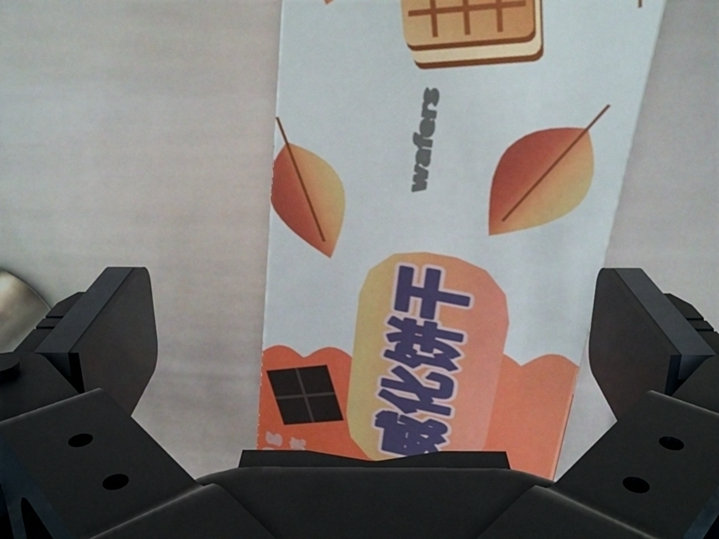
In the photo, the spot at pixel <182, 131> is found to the left of the gripper.
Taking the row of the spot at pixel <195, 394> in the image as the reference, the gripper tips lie above it.
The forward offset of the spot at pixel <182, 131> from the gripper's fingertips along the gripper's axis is 11 cm.
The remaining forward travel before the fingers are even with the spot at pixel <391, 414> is 4 cm.
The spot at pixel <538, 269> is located 5 cm from the end effector's fingertips.
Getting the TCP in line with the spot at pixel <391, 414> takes 1 cm right and 5 cm down.
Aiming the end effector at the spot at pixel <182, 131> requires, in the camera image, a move up.
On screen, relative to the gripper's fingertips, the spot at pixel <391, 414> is lower.
